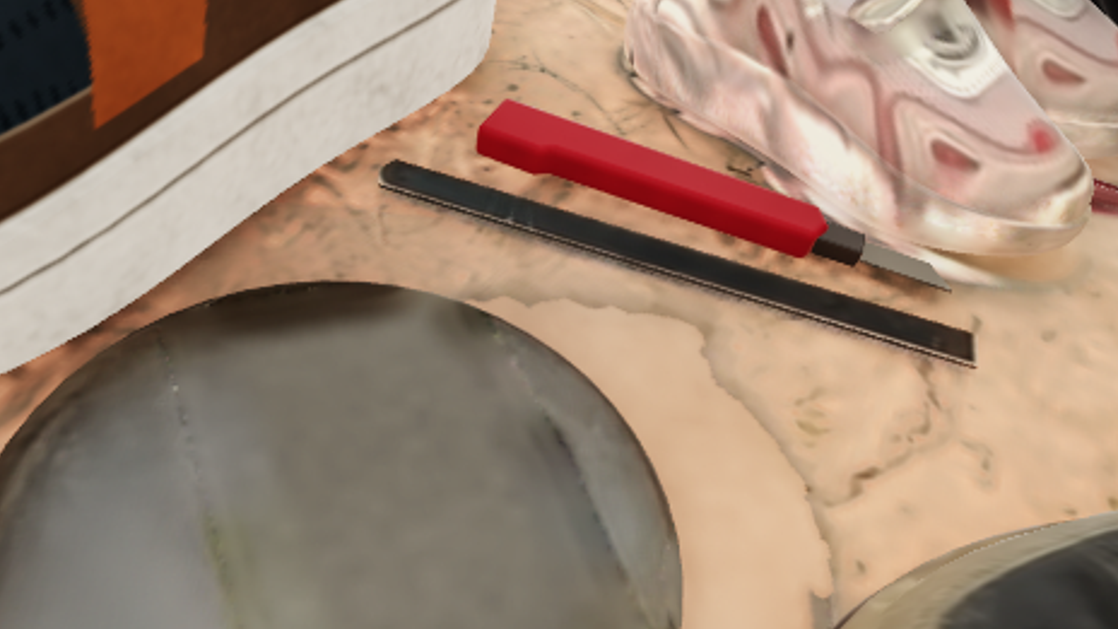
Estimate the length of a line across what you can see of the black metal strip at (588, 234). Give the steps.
True size ≈ 17.4 cm
Edge pixels: (378, 171), (978, 352)
Apparent size = √((978 − 378)² + (352 − 171)²) = 627 px
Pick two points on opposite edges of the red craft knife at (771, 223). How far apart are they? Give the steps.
True size ≈ 14.2 cm
Edge pixels: (482, 122), (949, 286)
Apparent size = √((949 − 482)² + (286 − 122)²) = 495 px
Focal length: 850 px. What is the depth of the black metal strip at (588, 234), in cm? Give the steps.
Depth = focal length × true size / apparent size = 850 × 17.4 / 627 = 23.6 cm
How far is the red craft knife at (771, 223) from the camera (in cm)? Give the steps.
Depth = focal length × true size / apparent size = 850 × 14.2 / 495 = 24.4 cm
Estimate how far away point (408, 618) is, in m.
0.16
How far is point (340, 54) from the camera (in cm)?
22.2
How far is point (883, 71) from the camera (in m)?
0.24
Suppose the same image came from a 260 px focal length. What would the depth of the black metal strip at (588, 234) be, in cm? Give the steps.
Depth = focal length × true size / apparent size = 260 × 17.4 / 627 = 7.2 cm
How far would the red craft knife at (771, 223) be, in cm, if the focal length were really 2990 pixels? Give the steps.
Depth = focal length × true size / apparent size = 2990 × 14.2 / 495 = 85.8 cm
